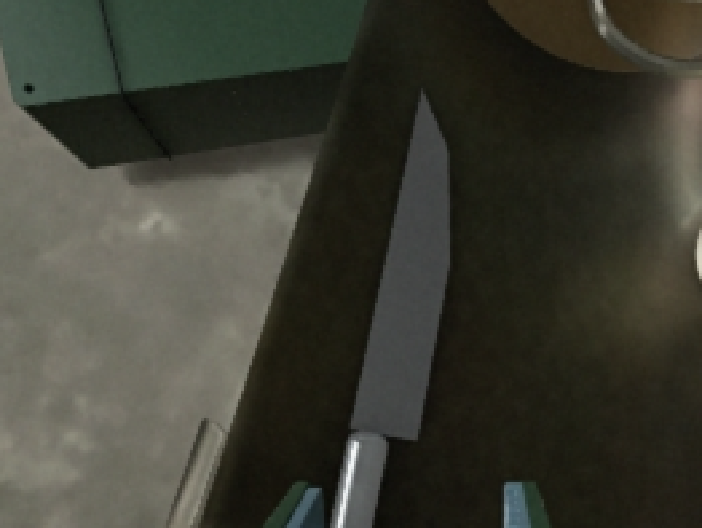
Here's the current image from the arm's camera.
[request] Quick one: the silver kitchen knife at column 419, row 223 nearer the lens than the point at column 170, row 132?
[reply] yes
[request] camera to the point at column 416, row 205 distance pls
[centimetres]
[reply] The depth is 32.9 cm.
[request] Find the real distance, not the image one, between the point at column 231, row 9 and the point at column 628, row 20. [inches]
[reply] Around 27.7 in, point to point.
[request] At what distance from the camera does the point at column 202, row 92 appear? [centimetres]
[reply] Looks like 91.7 cm.
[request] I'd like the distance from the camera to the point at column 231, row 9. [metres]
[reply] 0.919 m from the camera.
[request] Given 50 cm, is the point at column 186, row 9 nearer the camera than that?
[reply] no
